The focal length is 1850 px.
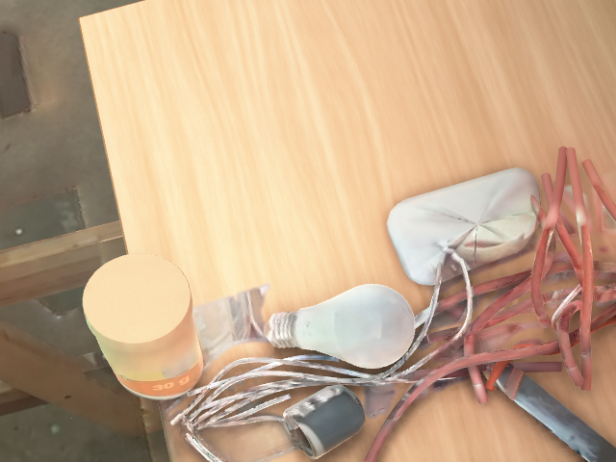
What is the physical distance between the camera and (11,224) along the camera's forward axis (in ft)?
7.488

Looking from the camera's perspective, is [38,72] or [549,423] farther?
[38,72]

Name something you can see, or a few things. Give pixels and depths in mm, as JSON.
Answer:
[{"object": "white light bulb", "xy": [351, 316], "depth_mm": 1268}, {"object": "white rounded slab", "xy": [440, 219], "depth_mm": 1353}, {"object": "knife", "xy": [581, 438], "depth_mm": 1258}, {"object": "dark grey cylinder", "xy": [336, 407], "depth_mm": 1248}]

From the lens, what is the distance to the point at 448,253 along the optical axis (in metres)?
1.338

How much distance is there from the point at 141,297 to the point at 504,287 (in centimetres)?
26.6

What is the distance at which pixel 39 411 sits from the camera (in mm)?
2139

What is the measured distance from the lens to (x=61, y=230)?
2272 mm

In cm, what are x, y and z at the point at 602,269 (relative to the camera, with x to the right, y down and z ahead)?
(20.9, 2.8, 131.1)

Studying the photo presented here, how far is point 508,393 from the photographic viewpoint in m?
1.280

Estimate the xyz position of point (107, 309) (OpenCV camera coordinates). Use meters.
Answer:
(-0.134, 0.053, 1.237)

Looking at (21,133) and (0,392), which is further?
(21,133)

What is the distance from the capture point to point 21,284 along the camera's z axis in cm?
184.8

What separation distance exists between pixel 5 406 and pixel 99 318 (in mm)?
795

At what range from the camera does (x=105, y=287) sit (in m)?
1.246

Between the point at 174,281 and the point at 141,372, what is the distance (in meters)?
0.071

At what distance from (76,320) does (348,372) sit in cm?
95.4

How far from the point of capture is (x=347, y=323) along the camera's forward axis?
1.269 m

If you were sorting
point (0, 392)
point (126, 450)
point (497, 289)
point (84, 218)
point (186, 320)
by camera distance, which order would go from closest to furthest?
point (186, 320) → point (497, 289) → point (0, 392) → point (126, 450) → point (84, 218)
